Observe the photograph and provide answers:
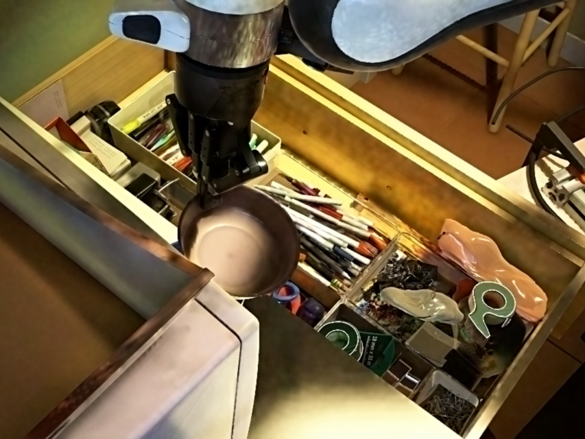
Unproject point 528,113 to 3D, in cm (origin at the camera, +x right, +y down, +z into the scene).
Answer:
(71.7, -32.2, 245.0)

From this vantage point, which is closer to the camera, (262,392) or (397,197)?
(262,392)

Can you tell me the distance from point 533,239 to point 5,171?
0.748 meters

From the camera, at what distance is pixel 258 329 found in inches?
21.44

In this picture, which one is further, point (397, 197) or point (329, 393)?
point (397, 197)

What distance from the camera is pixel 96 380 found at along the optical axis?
42.6 cm

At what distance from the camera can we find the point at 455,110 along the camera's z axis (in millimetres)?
2426

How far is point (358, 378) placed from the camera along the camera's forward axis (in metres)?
0.854

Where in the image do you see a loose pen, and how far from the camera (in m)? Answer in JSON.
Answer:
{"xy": [301, 205], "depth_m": 1.175}

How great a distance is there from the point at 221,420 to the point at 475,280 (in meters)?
0.607

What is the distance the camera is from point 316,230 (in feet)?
3.794

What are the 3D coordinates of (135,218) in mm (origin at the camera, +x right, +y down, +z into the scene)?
(-113, -1, 575)

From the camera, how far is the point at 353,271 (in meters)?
1.135

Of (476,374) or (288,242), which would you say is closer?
(288,242)

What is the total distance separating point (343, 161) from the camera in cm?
123.2

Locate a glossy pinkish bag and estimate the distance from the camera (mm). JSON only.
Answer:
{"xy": [483, 252], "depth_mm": 1120}

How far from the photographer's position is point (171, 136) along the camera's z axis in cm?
125.5

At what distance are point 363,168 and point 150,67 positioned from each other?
406 mm

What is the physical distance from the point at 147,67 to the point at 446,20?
90.1cm
